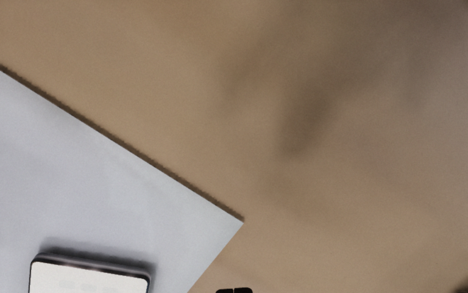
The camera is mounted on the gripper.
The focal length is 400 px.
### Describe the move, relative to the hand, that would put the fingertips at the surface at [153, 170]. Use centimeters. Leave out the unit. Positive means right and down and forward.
[-3.9, -4.5, 4.4]

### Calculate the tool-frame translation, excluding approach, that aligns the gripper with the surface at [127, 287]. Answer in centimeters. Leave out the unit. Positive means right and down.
[-5.6, 2.0]

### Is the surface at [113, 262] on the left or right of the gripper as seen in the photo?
left

